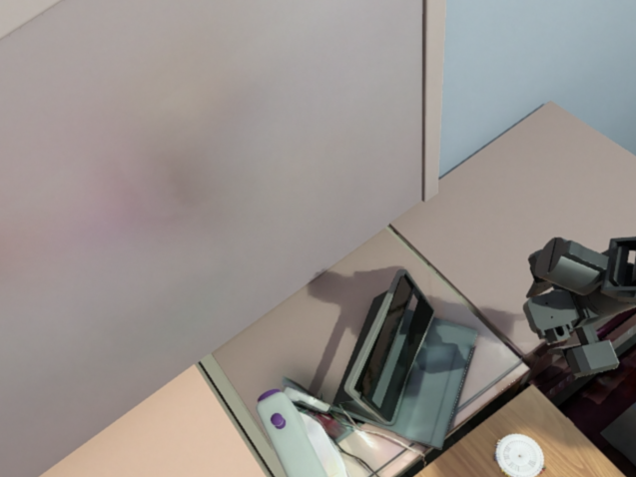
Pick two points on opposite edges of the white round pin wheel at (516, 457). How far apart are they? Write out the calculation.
Real size ~ 7.8 cm
Opposite edges: (497, 462), (542, 451)
Size in the image = sqrt((542 - 497)**2 + (462 - 451)**2) = 46 px
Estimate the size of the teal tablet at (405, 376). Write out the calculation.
Real size ~ 25.0 cm
Opposite edges: (385, 428), (433, 308)
Size in the image = sqrt((433 - 385)**2 + (428 - 308)**2) = 129 px
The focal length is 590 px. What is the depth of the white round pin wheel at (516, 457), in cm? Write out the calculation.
Depth = focal length * real size / size in the image = 590 * 7.8 / 46 = 100.0 cm
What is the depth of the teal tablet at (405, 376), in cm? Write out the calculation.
Depth = focal length * real size / size in the image = 590 * 25.0 / 129 = 114.3 cm
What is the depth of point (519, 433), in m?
1.038
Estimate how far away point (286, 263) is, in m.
1.191
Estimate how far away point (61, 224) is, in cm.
79.1
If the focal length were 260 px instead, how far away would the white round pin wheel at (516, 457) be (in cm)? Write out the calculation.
Depth = focal length * real size / size in the image = 260 * 7.8 / 46 = 44.1 cm
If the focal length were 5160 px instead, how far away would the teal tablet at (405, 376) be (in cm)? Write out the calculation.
Depth = focal length * real size / size in the image = 5160 * 25.0 / 129 = 1000.0 cm
